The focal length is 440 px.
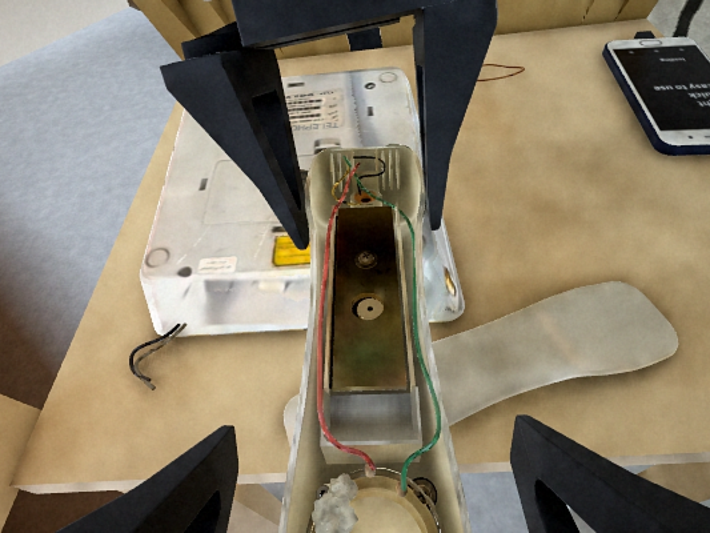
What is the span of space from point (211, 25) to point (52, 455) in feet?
1.174

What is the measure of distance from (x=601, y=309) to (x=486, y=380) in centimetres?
8.0

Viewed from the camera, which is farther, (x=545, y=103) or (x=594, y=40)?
(x=594, y=40)

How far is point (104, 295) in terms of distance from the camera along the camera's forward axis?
0.277 metres

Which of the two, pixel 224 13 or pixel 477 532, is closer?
pixel 224 13

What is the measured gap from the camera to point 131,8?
1.549 metres

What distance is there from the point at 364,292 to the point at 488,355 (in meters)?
0.087

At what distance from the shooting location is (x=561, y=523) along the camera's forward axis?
0.302 ft

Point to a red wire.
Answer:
(327, 251)

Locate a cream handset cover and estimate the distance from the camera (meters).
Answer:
[584, 315], 0.223 meters

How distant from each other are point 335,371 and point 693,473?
1.211 ft

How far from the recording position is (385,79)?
333 millimetres

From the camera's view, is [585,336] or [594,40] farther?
[594,40]

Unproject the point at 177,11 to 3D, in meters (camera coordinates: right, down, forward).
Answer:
(-0.150, -0.217, 0.378)

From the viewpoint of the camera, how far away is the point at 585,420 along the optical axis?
20.9 centimetres

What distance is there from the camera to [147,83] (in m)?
1.239

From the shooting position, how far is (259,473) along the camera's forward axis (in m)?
0.207

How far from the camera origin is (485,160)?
0.322 m

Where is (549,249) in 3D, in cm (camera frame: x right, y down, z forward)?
(11.9, -1.0, 27.0)

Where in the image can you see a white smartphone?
[677,68]
